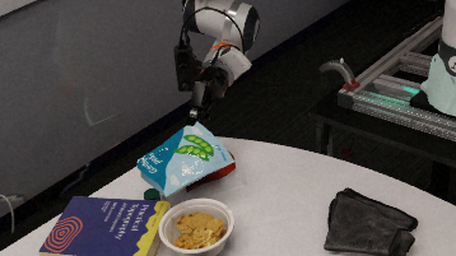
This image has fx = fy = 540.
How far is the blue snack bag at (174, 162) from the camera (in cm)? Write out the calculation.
Real size ≈ 18.4 cm
Endpoints: (143, 180), (217, 140)
Size in the image = sqrt((217 - 143)^2 + (180 - 140)^2) = 84 px
Distance from the camera = focal length * real size / size in the image = 540 * 18.4 / 84 = 118.3 cm
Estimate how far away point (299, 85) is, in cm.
297.8
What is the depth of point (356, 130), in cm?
119.3
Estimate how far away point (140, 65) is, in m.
2.641
